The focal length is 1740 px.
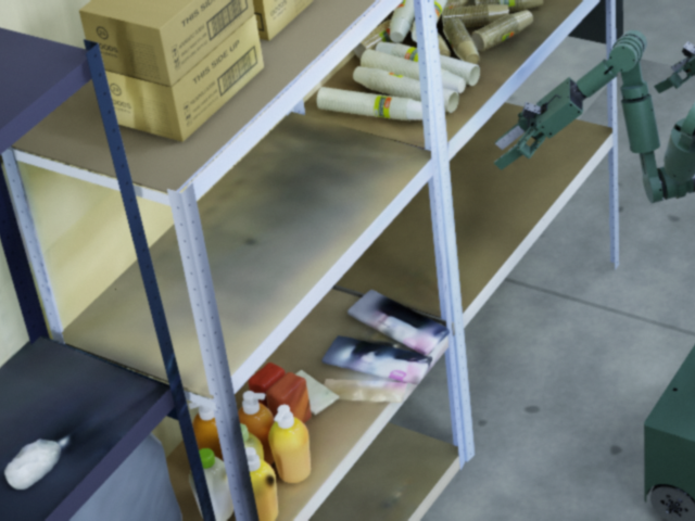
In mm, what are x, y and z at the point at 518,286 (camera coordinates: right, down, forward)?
(500, 75, 5082)

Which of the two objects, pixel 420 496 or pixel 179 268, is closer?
pixel 179 268

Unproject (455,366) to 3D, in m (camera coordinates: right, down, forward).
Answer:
(0.269, 0.264, 4.332)

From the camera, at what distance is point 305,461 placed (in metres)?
3.859

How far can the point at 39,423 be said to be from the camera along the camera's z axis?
329.8 cm

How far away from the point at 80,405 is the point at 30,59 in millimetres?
759

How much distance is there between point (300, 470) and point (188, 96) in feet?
3.445

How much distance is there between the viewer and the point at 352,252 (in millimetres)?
3701

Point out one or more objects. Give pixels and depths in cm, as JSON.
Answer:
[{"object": "yellow pump bottle", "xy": [285, 436], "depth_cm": 380.1}]

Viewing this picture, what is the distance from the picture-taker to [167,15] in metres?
3.081

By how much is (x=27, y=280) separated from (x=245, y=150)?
0.537 metres

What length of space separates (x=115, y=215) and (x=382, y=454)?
1.230 meters

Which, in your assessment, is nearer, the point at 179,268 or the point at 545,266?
the point at 179,268

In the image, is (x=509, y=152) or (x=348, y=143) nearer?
(x=509, y=152)

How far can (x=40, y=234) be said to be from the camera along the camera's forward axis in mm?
3430

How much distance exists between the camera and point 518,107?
4.945m

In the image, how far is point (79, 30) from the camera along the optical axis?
339.1 cm

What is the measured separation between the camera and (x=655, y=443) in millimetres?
4149
